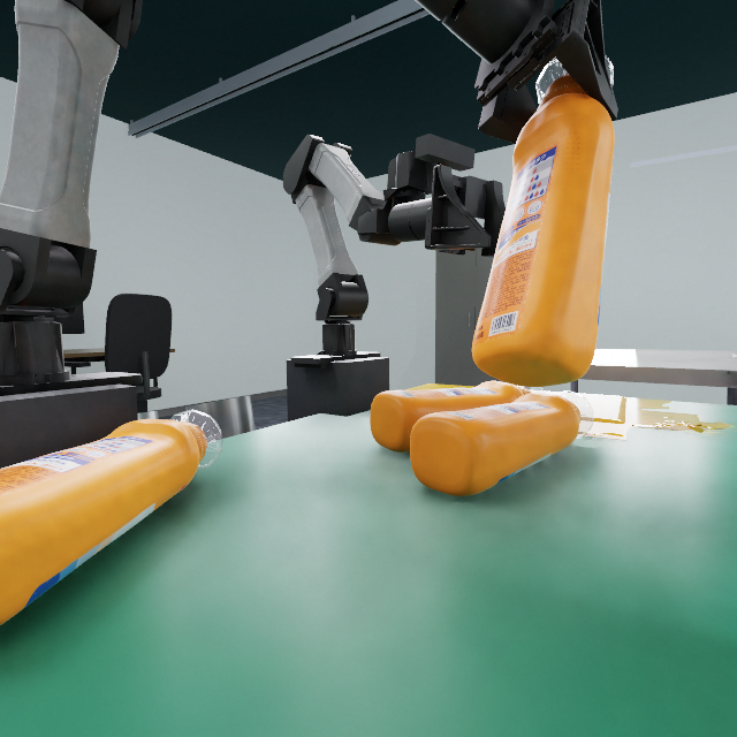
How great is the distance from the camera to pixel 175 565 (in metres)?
0.29

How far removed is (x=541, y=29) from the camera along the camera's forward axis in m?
0.34

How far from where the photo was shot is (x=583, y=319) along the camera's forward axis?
0.30m

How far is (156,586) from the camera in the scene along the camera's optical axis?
265 mm

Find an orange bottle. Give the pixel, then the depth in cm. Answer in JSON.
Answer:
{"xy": [560, 265], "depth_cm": 30.8}

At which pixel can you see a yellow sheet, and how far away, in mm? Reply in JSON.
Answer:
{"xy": [615, 420], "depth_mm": 702}

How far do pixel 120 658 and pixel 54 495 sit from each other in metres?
0.10

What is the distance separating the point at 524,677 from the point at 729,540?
0.22 meters

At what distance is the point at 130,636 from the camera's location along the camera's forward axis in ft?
0.73

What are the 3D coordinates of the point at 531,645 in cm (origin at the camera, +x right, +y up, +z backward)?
(7.8, -13.2, -21.4)

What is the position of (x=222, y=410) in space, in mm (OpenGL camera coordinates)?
(-272, -79, -838)

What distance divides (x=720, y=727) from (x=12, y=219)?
56.6cm

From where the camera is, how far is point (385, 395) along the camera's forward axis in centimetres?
54.7

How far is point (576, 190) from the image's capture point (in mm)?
327

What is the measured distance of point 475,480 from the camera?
0.38m

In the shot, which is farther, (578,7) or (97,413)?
(97,413)

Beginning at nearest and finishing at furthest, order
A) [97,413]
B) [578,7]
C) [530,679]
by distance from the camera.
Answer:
[530,679], [578,7], [97,413]

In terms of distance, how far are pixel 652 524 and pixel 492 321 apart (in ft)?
0.66

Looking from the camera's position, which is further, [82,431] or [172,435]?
[82,431]
